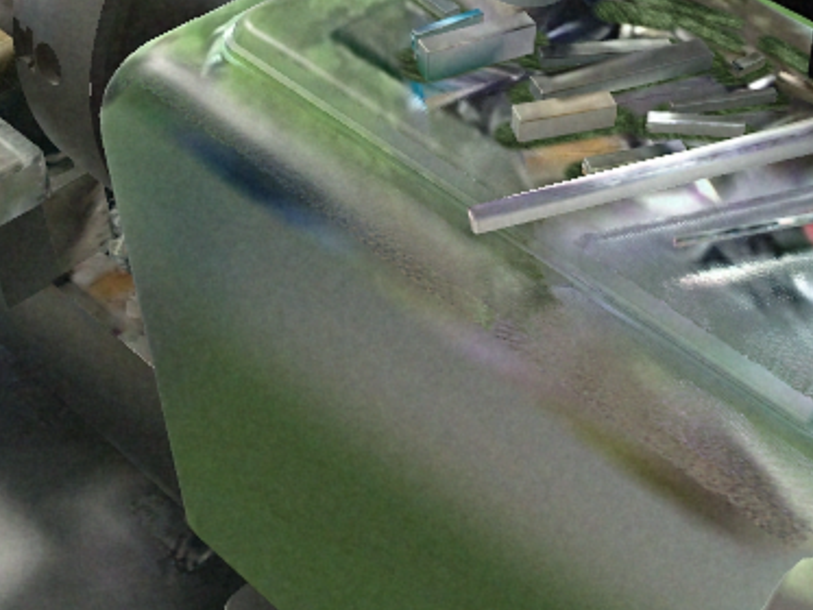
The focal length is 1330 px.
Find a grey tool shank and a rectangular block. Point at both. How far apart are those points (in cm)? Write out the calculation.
Grey tool shank: at (572, 55), depth ~ 80.7 cm
Rectangular block: at (456, 44), depth ~ 78.2 cm
Difference across the image ~ 6.8 cm
Depth difference = 80.7 - 78.2 = 2.5 cm
Total distance = sqrt(difference across the image**2 + depth difference**2) = sqrt(6.8**2 + 2.5**2) = 7.2 cm
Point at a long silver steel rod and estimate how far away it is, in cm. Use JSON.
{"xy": [628, 181], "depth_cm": 71.6}
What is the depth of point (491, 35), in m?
0.79
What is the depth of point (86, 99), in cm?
96.2
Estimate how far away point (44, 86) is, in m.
0.99
